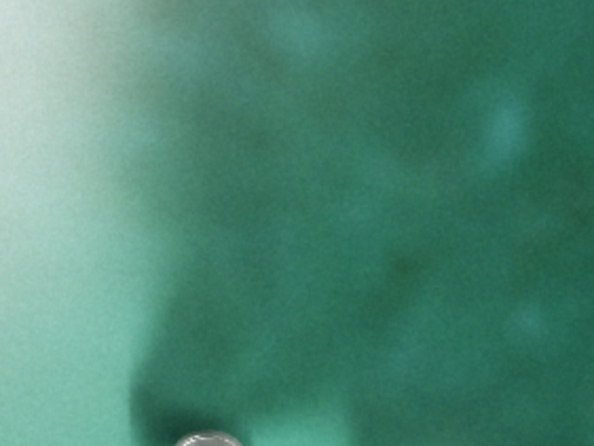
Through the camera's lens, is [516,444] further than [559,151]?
Yes

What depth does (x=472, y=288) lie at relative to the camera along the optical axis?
0.157 m

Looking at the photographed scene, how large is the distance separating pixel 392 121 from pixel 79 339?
0.168 feet

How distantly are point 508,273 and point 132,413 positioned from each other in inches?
2.18

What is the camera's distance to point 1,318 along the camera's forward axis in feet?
0.515

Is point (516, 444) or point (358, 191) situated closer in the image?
point (358, 191)

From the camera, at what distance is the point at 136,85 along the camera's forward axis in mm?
139

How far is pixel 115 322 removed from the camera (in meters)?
0.158

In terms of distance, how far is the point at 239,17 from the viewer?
0.443ft

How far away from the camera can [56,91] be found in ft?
0.457

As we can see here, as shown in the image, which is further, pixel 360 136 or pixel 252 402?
pixel 252 402

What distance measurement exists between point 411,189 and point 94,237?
4.0cm

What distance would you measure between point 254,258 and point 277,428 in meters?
0.030

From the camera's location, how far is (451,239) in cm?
15.3

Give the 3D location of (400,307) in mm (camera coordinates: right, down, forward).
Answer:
(14, 11, 158)

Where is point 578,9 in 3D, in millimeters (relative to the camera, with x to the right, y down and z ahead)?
(31, -23, 136)

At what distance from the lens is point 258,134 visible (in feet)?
0.470

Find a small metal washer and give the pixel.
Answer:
(225, 438)
